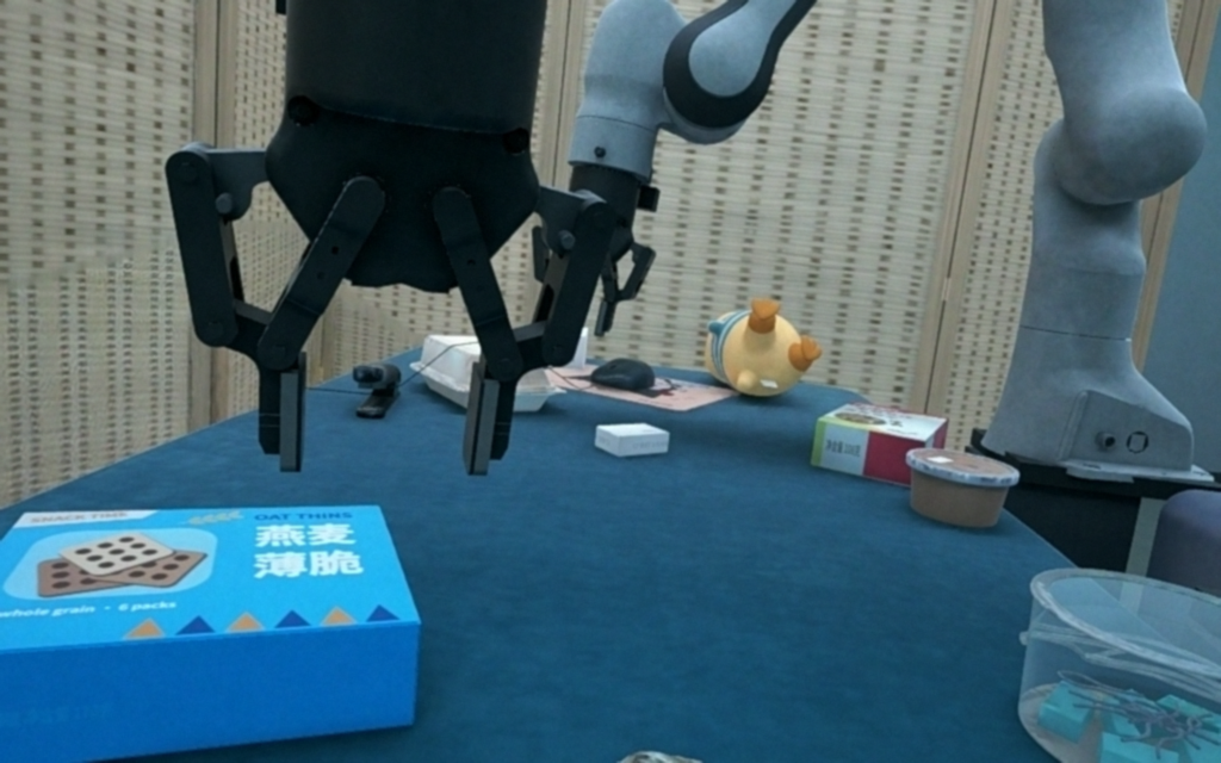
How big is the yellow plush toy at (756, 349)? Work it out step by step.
Real span ≈ 12.3 cm
Edge pixels: (723, 381), (786, 320)
Span in the image = √((786 − 723)² + (381 − 320)²) = 88 px
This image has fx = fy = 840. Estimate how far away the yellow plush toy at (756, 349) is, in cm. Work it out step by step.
Distance from the camera = focal length × real span / span in the image = 840 × 12.3 / 88 = 117.4 cm
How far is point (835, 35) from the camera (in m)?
1.65
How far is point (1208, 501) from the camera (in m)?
0.75
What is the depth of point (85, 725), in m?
0.29
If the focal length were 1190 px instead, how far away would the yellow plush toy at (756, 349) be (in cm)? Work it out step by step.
Distance from the camera = focal length × real span / span in the image = 1190 × 12.3 / 88 = 166.3 cm
